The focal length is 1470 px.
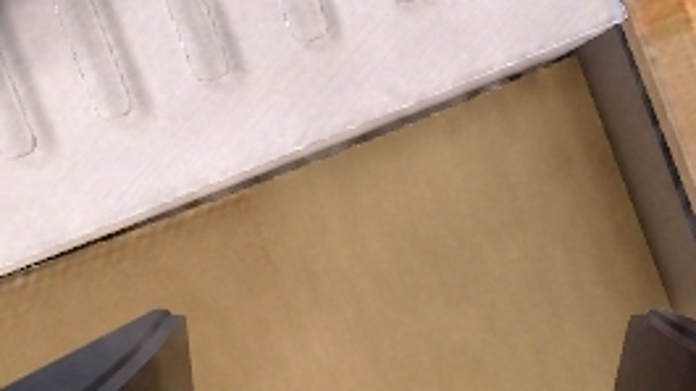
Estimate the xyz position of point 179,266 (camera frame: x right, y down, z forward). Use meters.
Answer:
(-0.041, 0.017, 0.355)

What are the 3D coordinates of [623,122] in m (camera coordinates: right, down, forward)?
(0.057, -0.015, 0.304)

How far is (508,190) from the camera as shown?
34.7 cm

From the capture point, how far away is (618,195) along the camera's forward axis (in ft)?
1.13

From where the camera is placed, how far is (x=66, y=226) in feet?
0.85

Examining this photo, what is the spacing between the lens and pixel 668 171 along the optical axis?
269 millimetres

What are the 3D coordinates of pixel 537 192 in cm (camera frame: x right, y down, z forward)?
(4.4, -0.1, 34.6)

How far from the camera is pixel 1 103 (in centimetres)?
25.8

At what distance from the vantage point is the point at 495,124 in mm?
346

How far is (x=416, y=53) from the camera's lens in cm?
25.5

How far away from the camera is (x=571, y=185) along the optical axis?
345 mm

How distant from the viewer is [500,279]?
34.8cm
